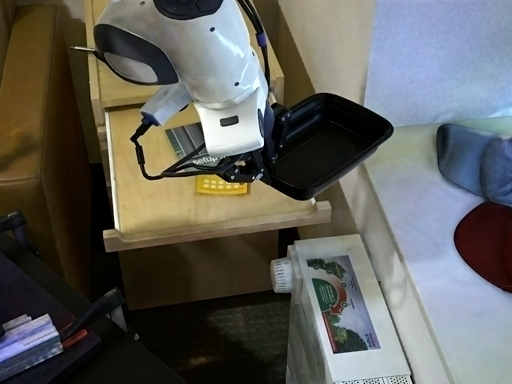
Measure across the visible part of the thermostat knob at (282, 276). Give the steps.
Actual span ≈ 6.1 cm
Edges: (280, 258), (284, 292)
Apparent span = √((284 − 280)² + (292 − 258)²) = 34 px
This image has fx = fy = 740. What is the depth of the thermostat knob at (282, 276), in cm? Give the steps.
Depth = focal length × actual span ÷ apparent span = 740 × 6.1 ÷ 34 = 132.8 cm
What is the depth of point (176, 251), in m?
1.776
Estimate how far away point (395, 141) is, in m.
1.275
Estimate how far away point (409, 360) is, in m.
1.149
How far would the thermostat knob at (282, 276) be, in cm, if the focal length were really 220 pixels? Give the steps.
Depth = focal length × actual span ÷ apparent span = 220 × 6.1 ÷ 34 = 39.5 cm
